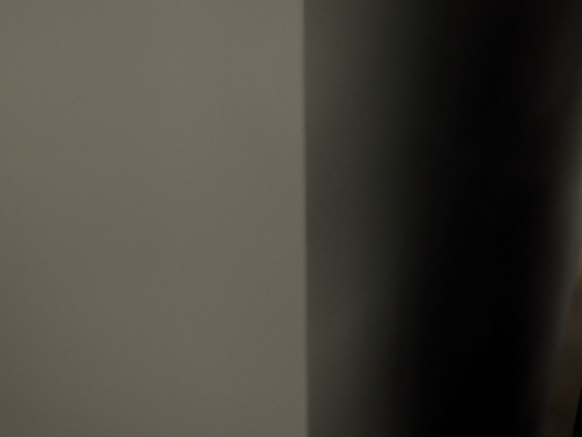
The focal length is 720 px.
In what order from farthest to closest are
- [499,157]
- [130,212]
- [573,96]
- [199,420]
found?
[573,96] → [499,157] → [199,420] → [130,212]

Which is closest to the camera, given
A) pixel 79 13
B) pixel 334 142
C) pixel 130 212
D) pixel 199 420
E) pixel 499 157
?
pixel 334 142

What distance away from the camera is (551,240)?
1.014 m

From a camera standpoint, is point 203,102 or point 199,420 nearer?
point 203,102

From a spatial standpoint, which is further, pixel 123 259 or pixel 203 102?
pixel 123 259

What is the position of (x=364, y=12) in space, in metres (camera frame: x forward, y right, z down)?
(0.475, 0.049, -0.135)

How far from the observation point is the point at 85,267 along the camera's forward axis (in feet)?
2.248

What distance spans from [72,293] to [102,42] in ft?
0.913

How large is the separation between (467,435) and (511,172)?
0.365m

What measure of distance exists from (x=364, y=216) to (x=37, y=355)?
46.3 centimetres

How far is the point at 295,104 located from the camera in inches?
17.79

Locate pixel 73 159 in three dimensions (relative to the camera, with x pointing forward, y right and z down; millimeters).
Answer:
(629, -186, -50)

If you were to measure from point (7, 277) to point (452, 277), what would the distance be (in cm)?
47.5

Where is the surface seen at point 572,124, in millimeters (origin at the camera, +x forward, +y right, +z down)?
(940, 371, -124)

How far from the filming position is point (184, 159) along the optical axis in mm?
538

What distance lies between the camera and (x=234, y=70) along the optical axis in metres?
0.473

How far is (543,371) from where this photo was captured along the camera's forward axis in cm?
120.0

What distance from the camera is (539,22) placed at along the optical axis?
0.739 meters

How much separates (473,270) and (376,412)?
8.05 inches

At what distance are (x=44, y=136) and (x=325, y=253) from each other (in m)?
0.288

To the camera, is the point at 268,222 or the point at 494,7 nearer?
the point at 268,222

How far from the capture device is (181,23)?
1.599ft

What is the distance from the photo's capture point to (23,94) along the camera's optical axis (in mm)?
640
